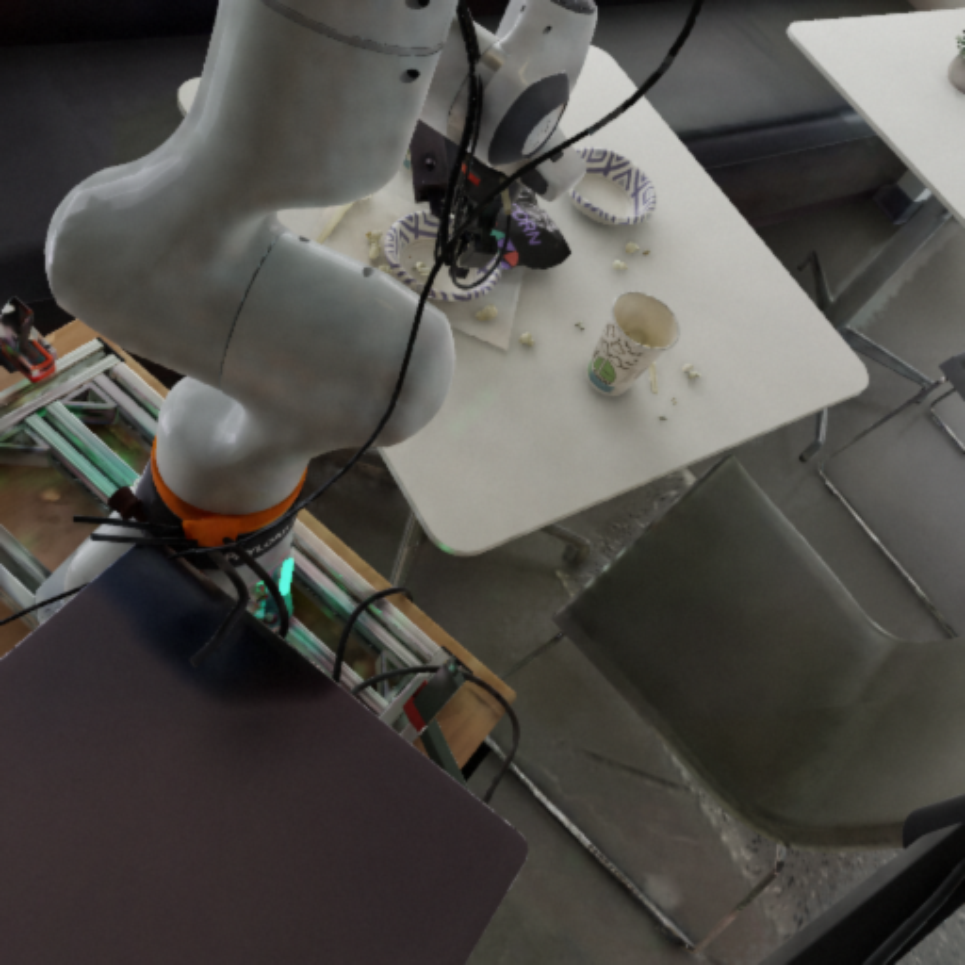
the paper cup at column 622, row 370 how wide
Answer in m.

0.07

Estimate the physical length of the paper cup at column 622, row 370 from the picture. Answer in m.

0.13

